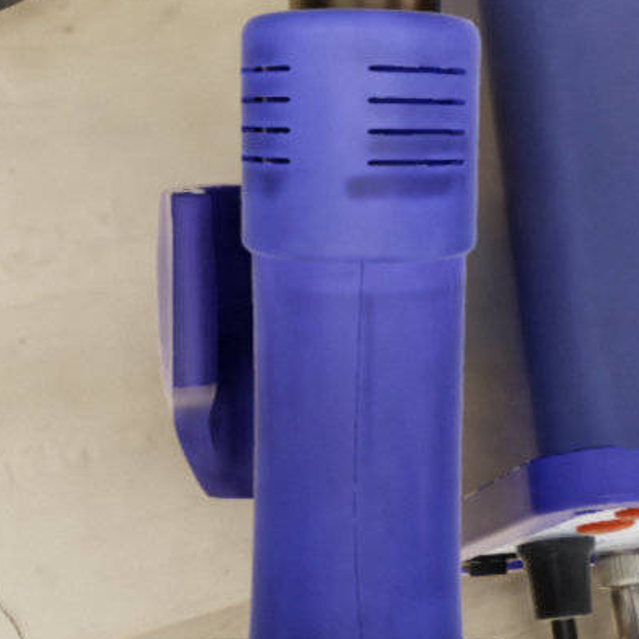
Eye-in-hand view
Is the spot at pixel x=218, y=260 nearer the camera than the spot at pixel x=631, y=463 is?
a. No
b. Yes
a

Report the depth value at the spot at pixel x=281, y=47.
a. 0.019 metres
b. 0.039 metres
c. 0.080 metres
d. 0.165 metres
d

For this image, determine the depth of the spot at pixel x=238, y=279.
a. 0.446 metres
b. 0.233 metres
c. 0.852 metres
b

distance from camera to the spot at pixel x=267, y=91?
a. 0.081 metres
b. 0.168 metres
b

Give me the direct distance from the spot at pixel x=267, y=91 to the spot at pixel x=499, y=518.
a. 0.139 metres
b. 0.090 metres
c. 0.058 metres
d. 0.037 metres
b

need distance the spot at pixel x=281, y=47 to the spot at pixel x=218, y=260
a. 0.516 metres
b. 0.266 metres
c. 0.071 metres
d. 0.137 metres
c

From this vantage point, how far off is the spot at pixel x=499, y=518?
a. 0.036 metres
b. 0.116 metres
c. 0.210 metres
d. 0.064 metres
c

